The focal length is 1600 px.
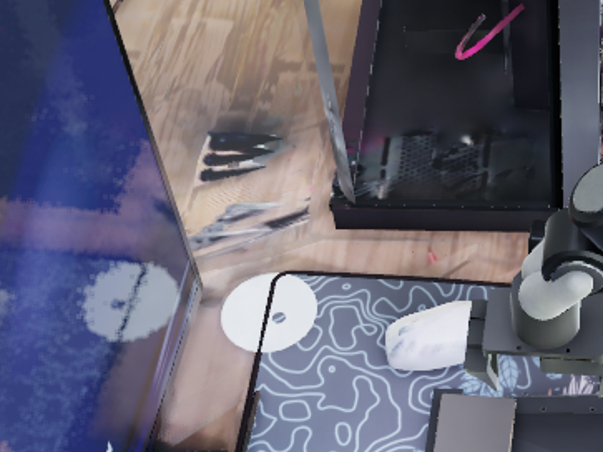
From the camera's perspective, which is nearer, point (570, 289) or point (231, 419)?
point (570, 289)

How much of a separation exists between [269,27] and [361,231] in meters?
0.336

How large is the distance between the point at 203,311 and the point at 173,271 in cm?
9.8

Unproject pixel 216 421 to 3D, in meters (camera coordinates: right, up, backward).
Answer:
(-0.082, -0.189, -1.551)

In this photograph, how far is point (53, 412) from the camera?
4.221ft

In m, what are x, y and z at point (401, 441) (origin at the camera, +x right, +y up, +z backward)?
(0.094, -0.203, -1.503)

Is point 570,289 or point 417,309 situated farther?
point 417,309

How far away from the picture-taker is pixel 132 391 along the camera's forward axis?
146.1cm

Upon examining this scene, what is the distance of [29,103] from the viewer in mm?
1205

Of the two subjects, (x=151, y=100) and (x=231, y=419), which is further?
(x=151, y=100)

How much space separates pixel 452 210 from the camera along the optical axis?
1.632 metres

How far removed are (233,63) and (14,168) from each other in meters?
0.702

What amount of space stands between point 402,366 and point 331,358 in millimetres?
75

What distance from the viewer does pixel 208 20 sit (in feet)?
6.275

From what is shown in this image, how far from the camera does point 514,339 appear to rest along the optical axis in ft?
4.358

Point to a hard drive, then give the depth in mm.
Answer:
[467,426], 1481 mm

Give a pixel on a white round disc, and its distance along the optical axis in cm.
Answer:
(279, 338), 159.9 cm

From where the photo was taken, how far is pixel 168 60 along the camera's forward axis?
1879 mm

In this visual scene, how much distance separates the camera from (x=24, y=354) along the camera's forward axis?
1.223m
